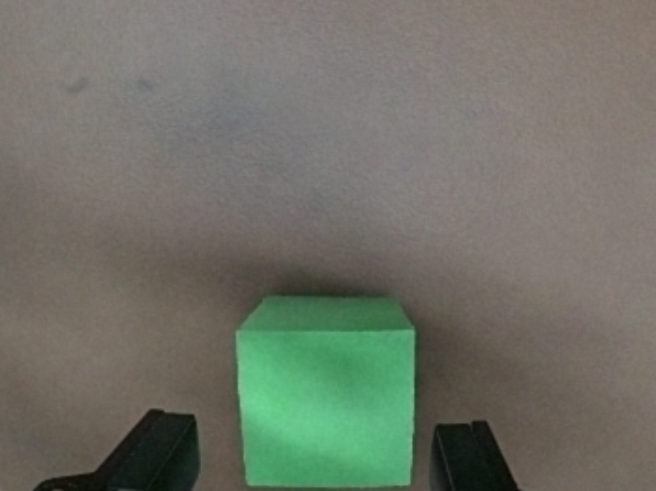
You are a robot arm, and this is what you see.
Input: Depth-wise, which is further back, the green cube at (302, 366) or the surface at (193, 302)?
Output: surface at (193, 302)
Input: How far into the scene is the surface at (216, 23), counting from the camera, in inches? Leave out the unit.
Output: 9.2
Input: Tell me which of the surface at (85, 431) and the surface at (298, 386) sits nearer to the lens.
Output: surface at (298, 386)
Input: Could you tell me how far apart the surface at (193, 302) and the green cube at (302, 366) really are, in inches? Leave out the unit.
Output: 3.2
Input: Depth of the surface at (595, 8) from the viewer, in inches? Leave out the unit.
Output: 8.9
